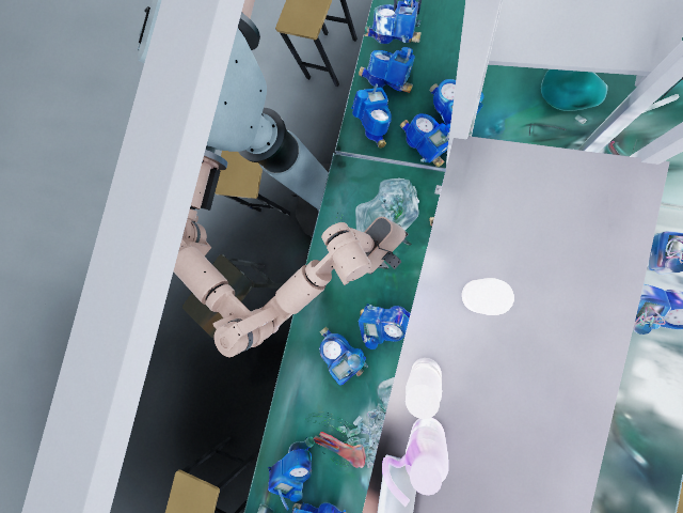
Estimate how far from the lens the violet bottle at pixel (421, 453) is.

Roughly 22.9 inches.

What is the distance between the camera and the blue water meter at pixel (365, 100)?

Roughly 47.1 inches.

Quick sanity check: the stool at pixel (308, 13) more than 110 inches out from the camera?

No.

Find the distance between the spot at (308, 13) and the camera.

Roughly 70.1 inches.

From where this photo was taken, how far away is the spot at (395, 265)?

Roughly 35.2 inches.

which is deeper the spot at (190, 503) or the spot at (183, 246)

The spot at (190, 503).

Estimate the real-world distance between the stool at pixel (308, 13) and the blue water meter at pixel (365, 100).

Roughly 36.9 inches.

